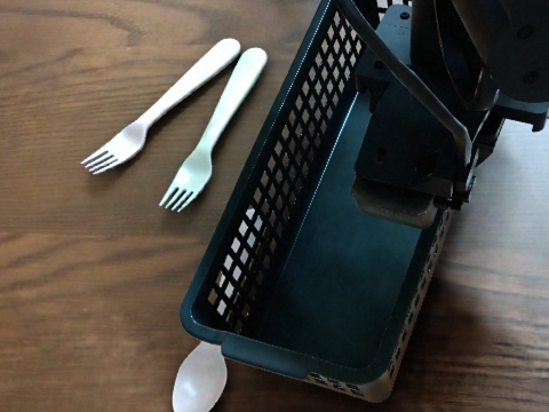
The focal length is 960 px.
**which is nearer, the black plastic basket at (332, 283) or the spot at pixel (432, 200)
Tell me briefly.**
Going with the spot at pixel (432, 200).

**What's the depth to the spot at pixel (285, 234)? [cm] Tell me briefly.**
65.6 centimeters or so.

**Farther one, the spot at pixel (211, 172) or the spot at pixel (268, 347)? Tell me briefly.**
That would be the spot at pixel (211, 172).

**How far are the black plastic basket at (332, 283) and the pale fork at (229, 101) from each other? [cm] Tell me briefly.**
Somewhere around 18.3 centimeters.

